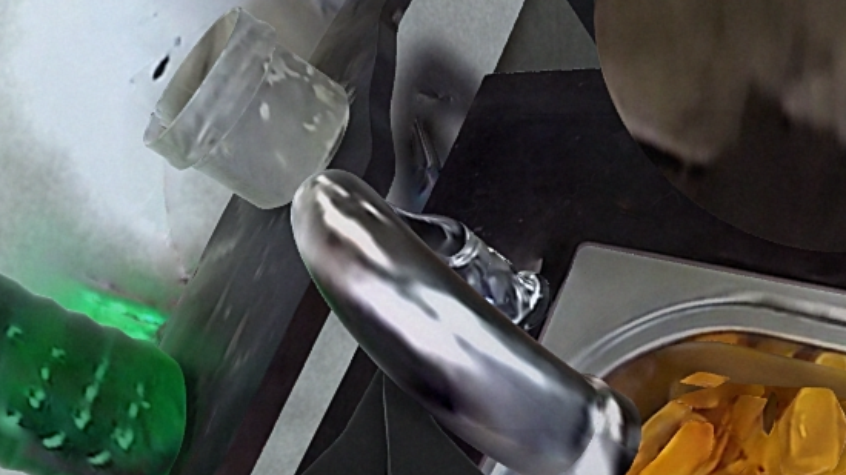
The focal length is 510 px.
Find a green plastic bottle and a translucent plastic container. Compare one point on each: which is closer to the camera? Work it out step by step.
Green plastic bottle: pixel (97, 401), depth ≈ 18.7 cm
Translucent plastic container: pixel (206, 114), depth ≈ 21.1 cm
Comparison: 18.7 < 21.1
Closer to the camera: green plastic bottle
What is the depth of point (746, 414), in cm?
25.0
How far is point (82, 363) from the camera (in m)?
0.189
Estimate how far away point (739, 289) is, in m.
0.224
